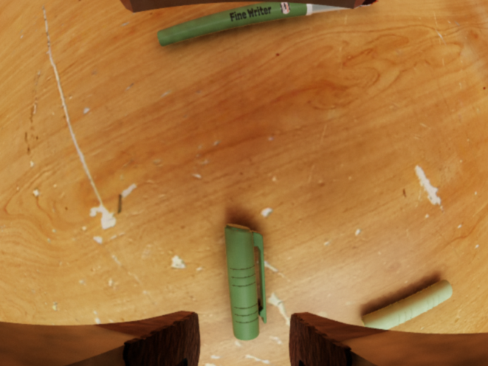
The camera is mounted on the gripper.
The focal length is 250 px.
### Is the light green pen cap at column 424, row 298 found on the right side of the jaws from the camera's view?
yes

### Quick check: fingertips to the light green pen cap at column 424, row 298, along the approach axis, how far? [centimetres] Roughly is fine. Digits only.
3

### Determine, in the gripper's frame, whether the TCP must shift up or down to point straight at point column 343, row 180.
up

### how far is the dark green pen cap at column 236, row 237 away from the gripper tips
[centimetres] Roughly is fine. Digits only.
4

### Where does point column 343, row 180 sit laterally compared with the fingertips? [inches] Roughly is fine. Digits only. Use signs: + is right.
2

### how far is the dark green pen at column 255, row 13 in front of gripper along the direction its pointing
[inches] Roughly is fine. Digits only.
1

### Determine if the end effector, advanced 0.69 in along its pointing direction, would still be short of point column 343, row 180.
yes

